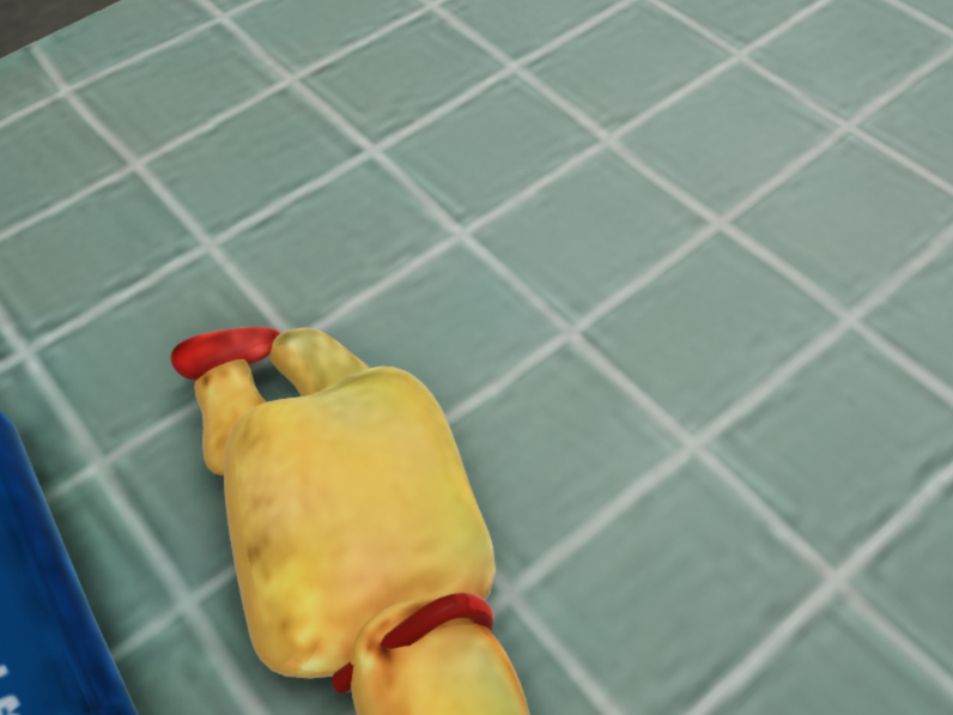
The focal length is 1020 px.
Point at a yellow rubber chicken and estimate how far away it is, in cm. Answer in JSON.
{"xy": [430, 672], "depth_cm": 15.5}
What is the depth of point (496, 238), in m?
0.246
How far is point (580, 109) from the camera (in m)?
0.272
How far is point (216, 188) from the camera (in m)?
0.263
